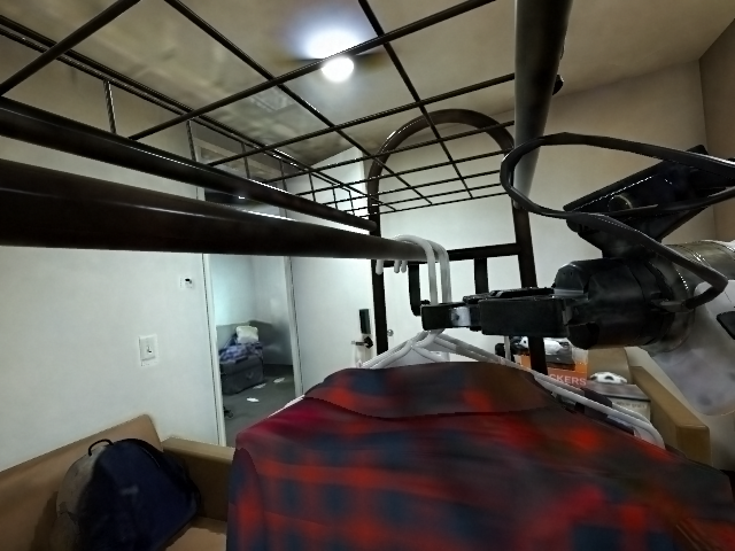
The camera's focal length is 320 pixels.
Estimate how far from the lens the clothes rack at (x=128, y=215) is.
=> Around 3.0 in.
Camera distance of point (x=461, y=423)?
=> That's 10.6 in.
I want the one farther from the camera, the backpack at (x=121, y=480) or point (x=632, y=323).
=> The backpack at (x=121, y=480) sits farther back.
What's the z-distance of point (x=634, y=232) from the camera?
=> Around 6.0 in.
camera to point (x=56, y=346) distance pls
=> Estimated at 54.3 in.
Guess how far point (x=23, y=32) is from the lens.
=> Roughly 4.3 in from the viewpoint.
